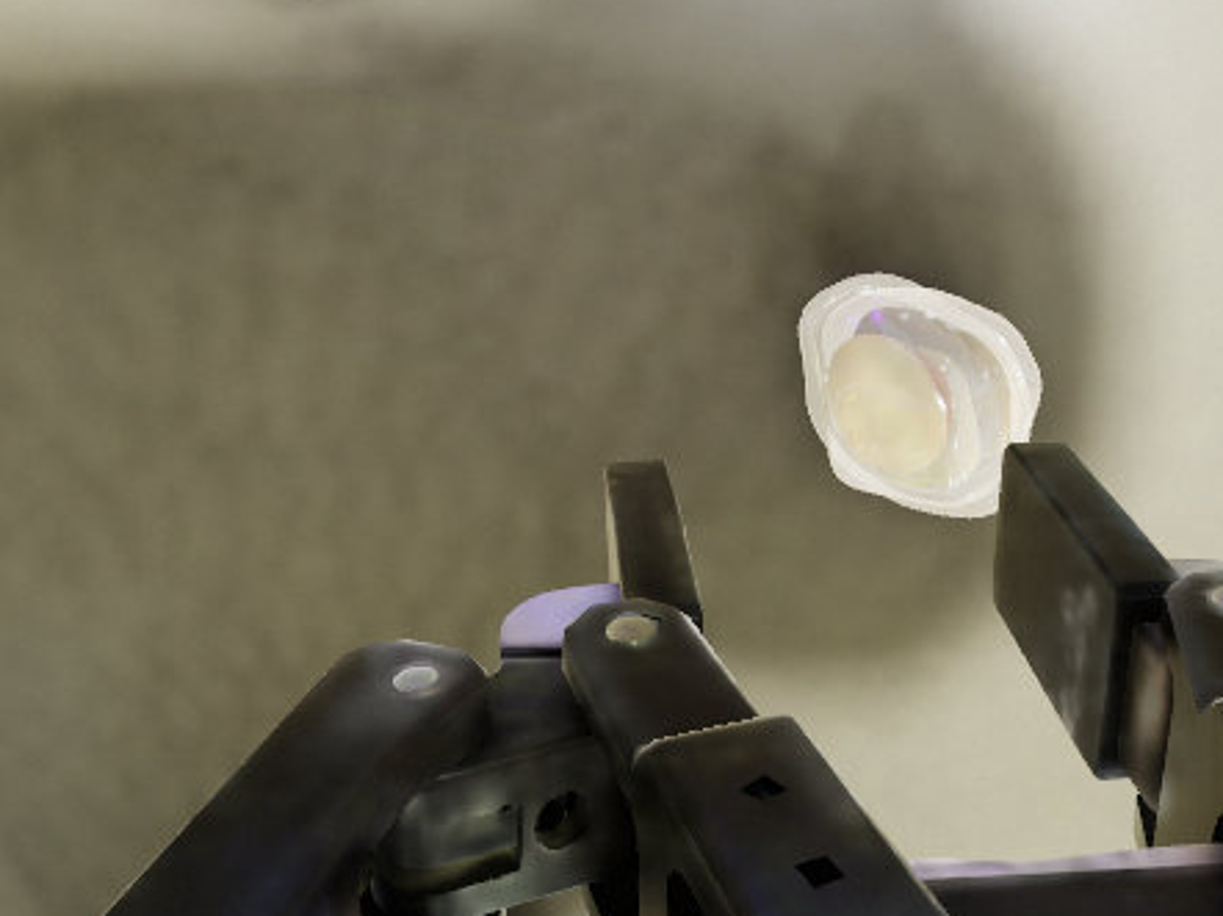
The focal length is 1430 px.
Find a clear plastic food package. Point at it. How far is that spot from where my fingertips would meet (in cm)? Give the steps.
Where the fingertips would meet: pixel (829, 525), depth ~ 17.1 cm
Clear plastic food package: pixel (936, 444), depth ~ 24.0 cm
Ahead = object depth - fingertip depth = 24.0 - 17.1 = 6.9 cm
Right of the fingertips ~ 2.9 cm
Down from the fingertips ~ -1.0 cm
Distance = sqrt(ahead**2 + right**2 + down**2) = sqrt(6.9**2 + 2.9**2 + (-1.0)**2) = 7.6 cm
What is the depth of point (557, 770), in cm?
11.9
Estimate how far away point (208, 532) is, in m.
0.278
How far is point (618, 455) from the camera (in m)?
0.275
